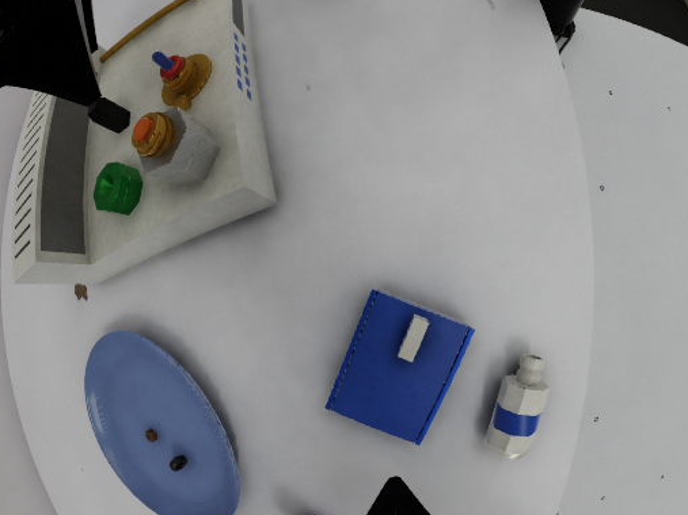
The left/right gap between the gripper fingers and the blue plate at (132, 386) measures 23 centimetres left.
Centering the claw on the container at (528, 407) means moving it 8 centimetres right and 0 centimetres up.
Right now, pixel (152, 80) is 30 centimetres from the gripper tips.
Measured against the claw, the nut at (122, 178) lies left.
The estimated depth of the box at (403, 386) from the camera is 17 centimetres.
